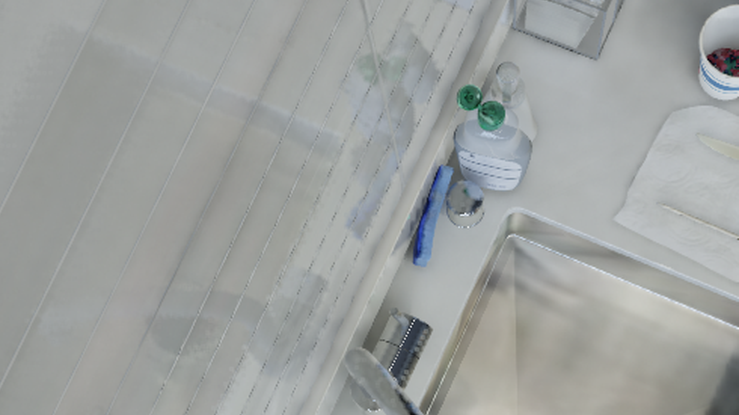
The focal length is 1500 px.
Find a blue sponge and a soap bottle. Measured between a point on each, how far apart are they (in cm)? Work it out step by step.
Blue sponge: at (423, 237), depth ≈ 173.0 cm
Soap bottle: at (504, 148), depth ≈ 164.2 cm
Difference across the image ≈ 12.3 cm
Depth difference = 173.0 - 164.2 = 8.8 cm
Straight-line distance = sqrt(difference across the image^2 + depth difference^2) = sqrt(12.3^2 + 8.8^2) = 15.1 cm
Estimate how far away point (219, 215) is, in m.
1.03
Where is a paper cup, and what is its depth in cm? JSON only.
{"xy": [723, 33], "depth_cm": 174.5}
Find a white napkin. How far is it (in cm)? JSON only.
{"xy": [677, 157], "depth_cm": 177.3}
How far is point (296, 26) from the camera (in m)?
1.02
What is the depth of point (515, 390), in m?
1.92
